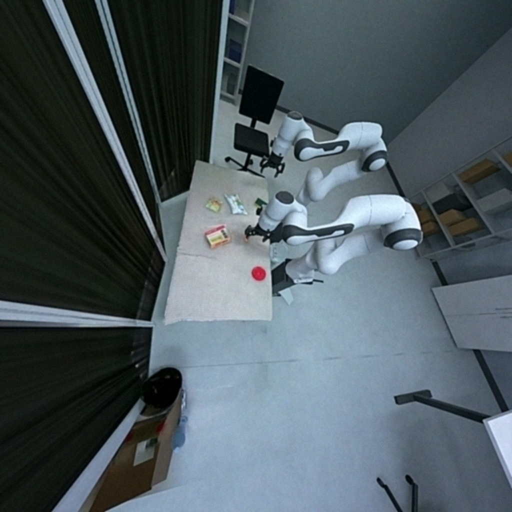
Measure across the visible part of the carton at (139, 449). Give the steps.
True size ≈ 33.4 cm
Edges: (123, 442), (169, 464)
Size in pixels = sqrt((169 - 123)^2 + (464 - 442)^2) = 51 px
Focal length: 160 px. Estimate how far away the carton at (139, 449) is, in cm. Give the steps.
Depth = focal length * true size / size in pixels = 160 * 33.4 / 51 = 104.8 cm
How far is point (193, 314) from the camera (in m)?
0.89
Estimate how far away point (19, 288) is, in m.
0.34
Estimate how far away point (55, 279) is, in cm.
42.6
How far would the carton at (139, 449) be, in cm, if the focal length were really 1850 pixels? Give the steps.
Depth = focal length * true size / size in pixels = 1850 * 33.4 / 51 = 1211.6 cm
